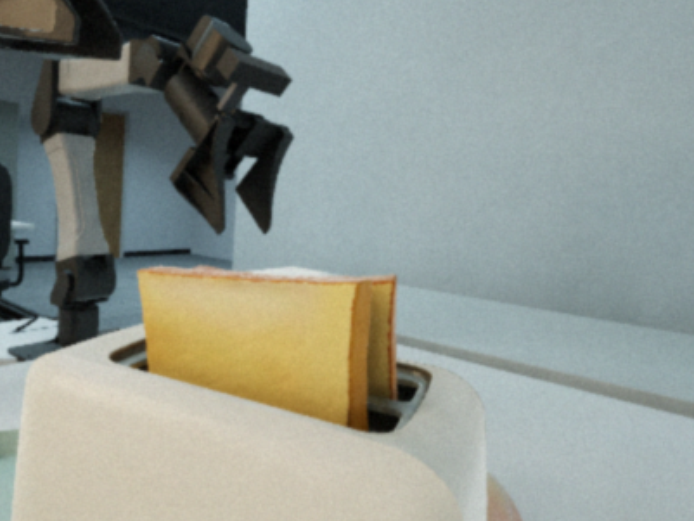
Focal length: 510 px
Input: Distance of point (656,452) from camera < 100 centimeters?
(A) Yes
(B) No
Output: (A) Yes
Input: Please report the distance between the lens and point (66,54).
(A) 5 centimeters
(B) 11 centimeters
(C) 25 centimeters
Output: (C) 25 centimeters
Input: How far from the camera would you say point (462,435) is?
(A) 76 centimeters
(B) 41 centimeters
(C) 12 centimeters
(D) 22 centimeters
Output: (D) 22 centimeters
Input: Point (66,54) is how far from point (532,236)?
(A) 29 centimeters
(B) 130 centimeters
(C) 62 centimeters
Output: (B) 130 centimeters
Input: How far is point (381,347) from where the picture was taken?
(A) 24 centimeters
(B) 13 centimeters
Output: (A) 24 centimeters
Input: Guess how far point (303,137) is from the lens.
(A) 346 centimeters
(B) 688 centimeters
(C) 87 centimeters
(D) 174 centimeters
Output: (D) 174 centimeters
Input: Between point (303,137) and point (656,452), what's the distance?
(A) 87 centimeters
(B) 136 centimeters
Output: (B) 136 centimeters
